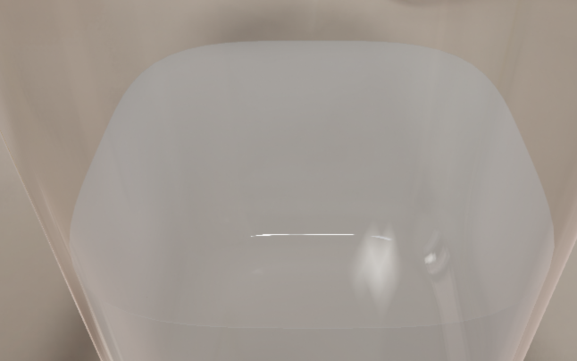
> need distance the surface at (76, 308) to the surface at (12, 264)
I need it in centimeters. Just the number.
2.6
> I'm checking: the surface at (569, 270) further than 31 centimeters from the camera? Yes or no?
no
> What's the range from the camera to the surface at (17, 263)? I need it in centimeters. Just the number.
16.8
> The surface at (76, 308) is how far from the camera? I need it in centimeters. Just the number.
15.6
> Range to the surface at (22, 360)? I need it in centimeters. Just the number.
14.5
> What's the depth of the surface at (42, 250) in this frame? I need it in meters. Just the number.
0.171
